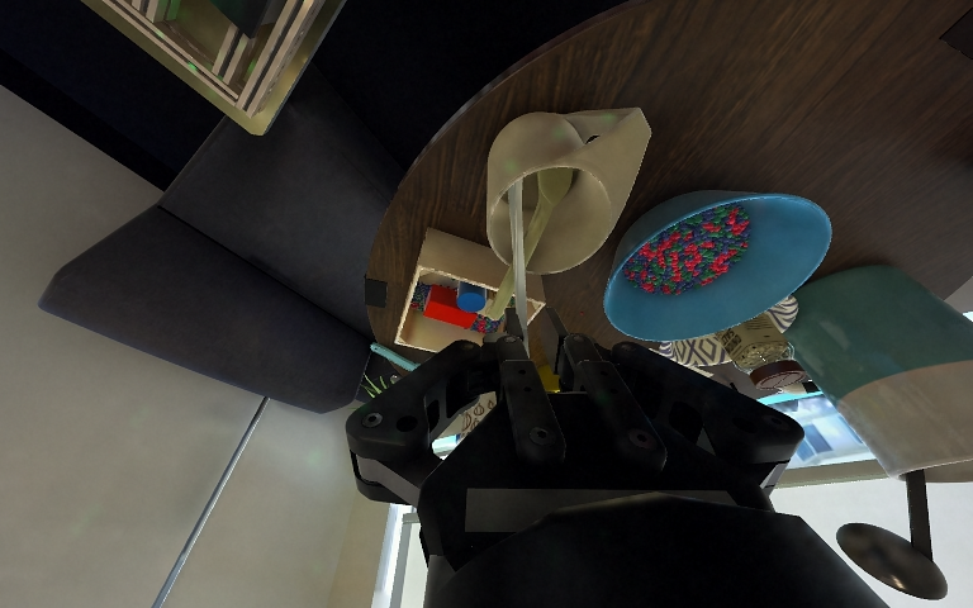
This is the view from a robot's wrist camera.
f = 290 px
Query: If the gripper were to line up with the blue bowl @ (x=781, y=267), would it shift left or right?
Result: right
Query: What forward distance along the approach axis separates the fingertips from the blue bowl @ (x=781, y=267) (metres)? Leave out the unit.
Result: 0.109
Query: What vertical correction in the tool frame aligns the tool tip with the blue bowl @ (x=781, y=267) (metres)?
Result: 0.002 up
